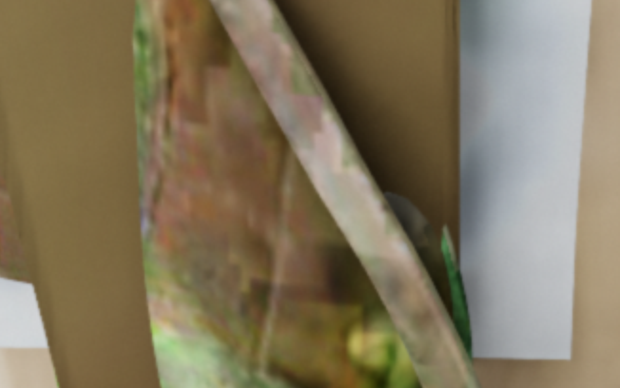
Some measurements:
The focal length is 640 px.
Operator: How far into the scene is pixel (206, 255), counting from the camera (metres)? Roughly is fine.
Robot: About 0.10m
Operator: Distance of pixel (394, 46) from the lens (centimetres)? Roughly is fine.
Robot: About 10cm
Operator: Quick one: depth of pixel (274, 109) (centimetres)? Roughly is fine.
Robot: About 9cm
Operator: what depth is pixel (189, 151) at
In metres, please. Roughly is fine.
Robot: About 0.10m
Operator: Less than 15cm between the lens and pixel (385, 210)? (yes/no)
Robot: Yes
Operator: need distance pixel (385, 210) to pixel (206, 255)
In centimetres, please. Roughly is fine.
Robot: About 3cm
